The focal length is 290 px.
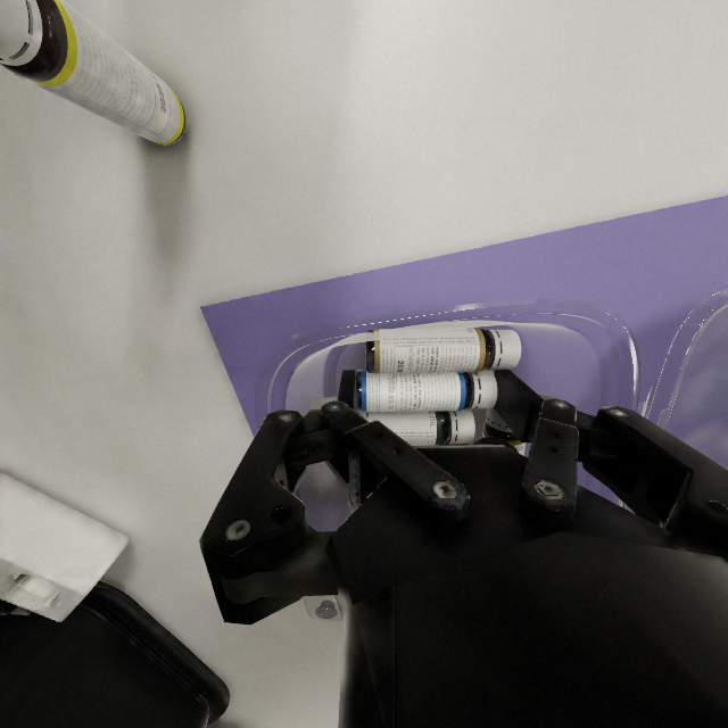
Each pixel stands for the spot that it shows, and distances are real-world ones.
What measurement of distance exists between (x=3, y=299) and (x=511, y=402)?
281 mm

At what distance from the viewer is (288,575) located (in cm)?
6.8

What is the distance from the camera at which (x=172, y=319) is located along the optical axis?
17.0 cm

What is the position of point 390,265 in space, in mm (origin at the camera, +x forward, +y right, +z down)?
(158, 14, -53)

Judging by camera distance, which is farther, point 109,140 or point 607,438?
point 109,140

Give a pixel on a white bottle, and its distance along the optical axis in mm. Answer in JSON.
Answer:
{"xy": [130, 99], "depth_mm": 103}

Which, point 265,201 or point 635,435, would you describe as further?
point 265,201

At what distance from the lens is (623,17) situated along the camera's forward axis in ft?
0.398

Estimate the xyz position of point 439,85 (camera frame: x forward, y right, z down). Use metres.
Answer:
(0.130, 0.033, -0.123)

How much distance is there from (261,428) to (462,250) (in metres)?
0.131

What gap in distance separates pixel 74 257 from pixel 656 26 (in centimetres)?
29.2

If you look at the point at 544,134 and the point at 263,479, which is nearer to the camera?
the point at 263,479

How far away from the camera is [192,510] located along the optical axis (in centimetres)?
22.6

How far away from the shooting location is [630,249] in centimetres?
15.3

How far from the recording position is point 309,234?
0.153 meters

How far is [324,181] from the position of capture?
0.144 m

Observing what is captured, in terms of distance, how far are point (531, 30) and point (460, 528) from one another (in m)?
0.193

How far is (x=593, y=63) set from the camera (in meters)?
0.127
